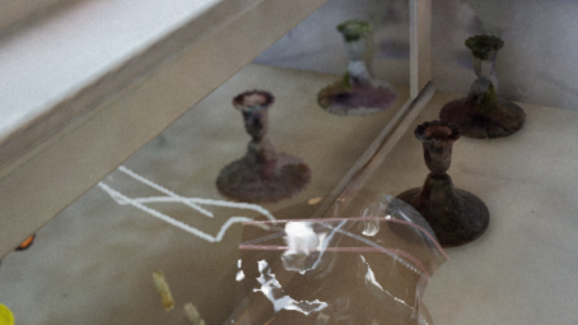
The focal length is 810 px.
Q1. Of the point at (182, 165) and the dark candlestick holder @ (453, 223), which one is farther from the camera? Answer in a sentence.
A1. Between the dark candlestick holder @ (453, 223) and the point at (182, 165), the more distant from the lens is the dark candlestick holder @ (453, 223).

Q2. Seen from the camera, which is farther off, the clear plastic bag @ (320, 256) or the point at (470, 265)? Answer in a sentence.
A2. Between the clear plastic bag @ (320, 256) and the point at (470, 265), the more distant from the lens is the point at (470, 265).

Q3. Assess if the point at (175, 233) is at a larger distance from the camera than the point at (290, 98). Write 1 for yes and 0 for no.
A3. 0

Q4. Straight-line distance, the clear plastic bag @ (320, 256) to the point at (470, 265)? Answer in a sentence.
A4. distance from the clear plastic bag @ (320, 256) to the point at (470, 265) is roughly 190 mm

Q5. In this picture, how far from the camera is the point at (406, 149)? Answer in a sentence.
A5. Looking through the camera, the point at (406, 149) is about 845 mm away.

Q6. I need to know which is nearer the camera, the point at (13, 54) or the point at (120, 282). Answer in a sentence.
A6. Measured from the camera, the closer of the point at (13, 54) and the point at (120, 282) is the point at (13, 54).

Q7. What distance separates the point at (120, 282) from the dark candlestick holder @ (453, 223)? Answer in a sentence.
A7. As the crow flies, the point at (120, 282) to the dark candlestick holder @ (453, 223) is 330 mm.

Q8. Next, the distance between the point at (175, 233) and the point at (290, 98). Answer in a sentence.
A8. The Euclidean distance from the point at (175, 233) to the point at (290, 98) measures 164 mm.

